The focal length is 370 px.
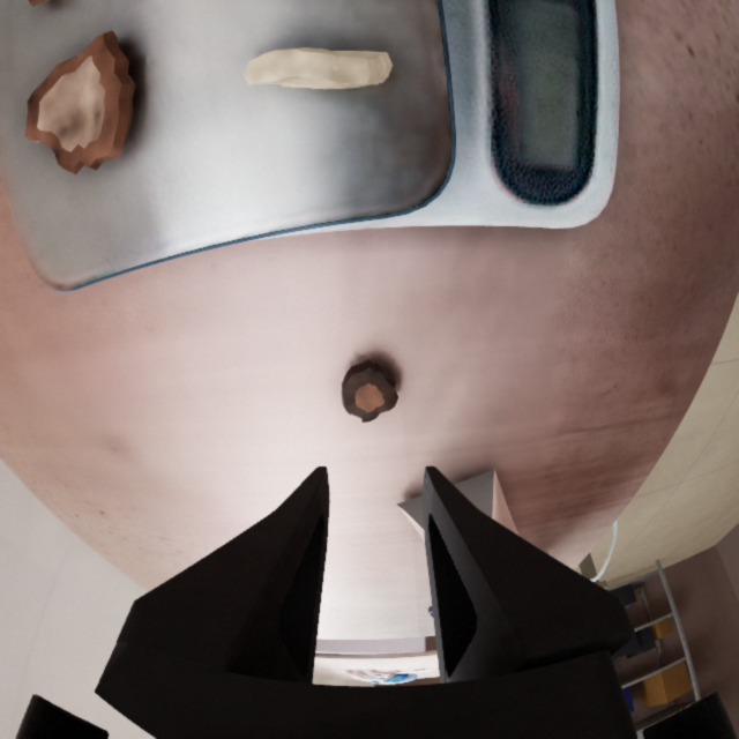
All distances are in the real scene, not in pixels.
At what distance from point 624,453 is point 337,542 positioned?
19.3cm

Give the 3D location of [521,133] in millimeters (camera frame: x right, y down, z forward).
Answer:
(38, -59, 73)

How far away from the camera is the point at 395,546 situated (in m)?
0.23

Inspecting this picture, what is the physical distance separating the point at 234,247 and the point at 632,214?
137 millimetres

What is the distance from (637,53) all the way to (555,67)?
4.6 cm

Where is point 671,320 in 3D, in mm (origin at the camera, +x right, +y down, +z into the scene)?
(133, -22, 123)

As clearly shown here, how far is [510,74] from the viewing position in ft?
0.21

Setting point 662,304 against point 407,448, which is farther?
point 407,448

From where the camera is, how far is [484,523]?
70mm

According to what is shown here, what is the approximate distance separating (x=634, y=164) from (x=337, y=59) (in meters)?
0.10

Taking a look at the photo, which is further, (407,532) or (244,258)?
(407,532)

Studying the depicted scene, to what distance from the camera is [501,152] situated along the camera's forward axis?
77 mm

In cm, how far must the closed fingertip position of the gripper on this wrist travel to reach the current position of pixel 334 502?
9.6

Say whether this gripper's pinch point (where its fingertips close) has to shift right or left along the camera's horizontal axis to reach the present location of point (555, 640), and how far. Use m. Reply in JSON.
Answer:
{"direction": "right", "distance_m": 0.022}

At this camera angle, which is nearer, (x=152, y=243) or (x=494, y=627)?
(x=494, y=627)

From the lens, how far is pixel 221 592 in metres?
0.05

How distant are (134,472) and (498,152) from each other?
0.24 meters

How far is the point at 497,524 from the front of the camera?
0.07 meters

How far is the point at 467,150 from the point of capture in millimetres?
77

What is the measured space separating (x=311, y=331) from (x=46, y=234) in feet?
0.31

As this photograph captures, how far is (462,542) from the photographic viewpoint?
0.214 feet

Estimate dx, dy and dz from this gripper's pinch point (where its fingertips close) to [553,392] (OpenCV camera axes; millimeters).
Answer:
(79, -26, 34)

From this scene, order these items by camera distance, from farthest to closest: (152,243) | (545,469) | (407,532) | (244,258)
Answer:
(407,532), (545,469), (244,258), (152,243)

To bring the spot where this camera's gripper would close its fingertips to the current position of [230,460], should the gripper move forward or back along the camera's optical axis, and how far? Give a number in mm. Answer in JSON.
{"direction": "forward", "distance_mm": 62}

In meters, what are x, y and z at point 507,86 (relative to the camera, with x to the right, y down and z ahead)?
(0.033, -0.068, 0.066)

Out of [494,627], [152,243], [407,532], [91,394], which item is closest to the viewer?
[494,627]

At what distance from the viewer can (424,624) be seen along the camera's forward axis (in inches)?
15.64
